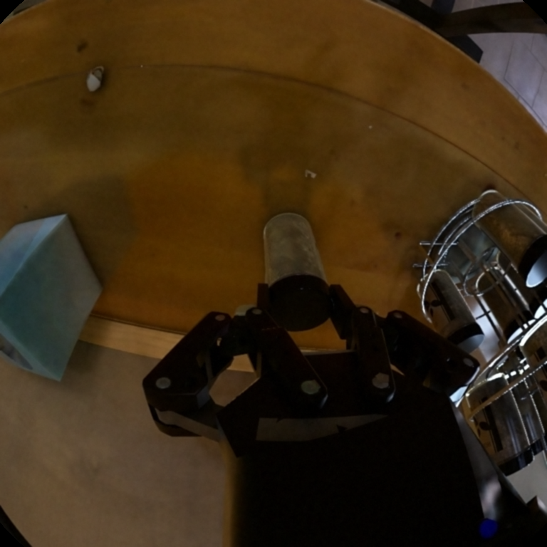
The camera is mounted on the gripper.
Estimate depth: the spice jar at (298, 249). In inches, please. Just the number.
6.8
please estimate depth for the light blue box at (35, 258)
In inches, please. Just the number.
6.3
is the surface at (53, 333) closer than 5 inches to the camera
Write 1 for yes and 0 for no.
0
